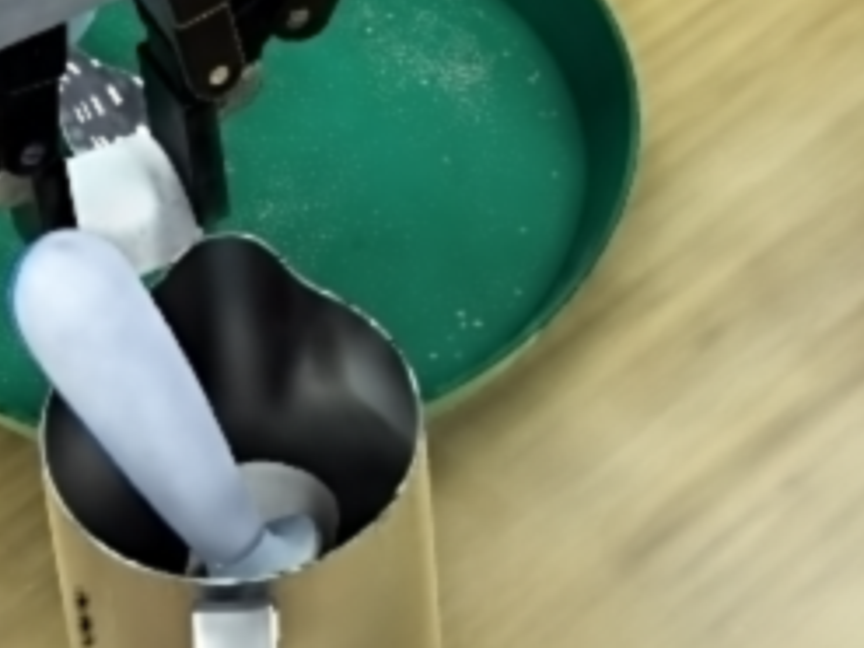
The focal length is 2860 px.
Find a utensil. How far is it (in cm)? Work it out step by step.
Pixel: (141, 376)
Edges: (102, 451), (198, 382)
Span in pixels = sqrt((198 - 102)^2 + (451 - 382)^2) = 118 px
Real span ≈ 2.1 cm
Depth = focal length * real span / span in pixels = 2860 * 2.1 / 118 = 50.9 cm
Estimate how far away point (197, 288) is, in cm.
54.0
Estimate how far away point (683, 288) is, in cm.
62.8
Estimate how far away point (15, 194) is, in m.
0.557
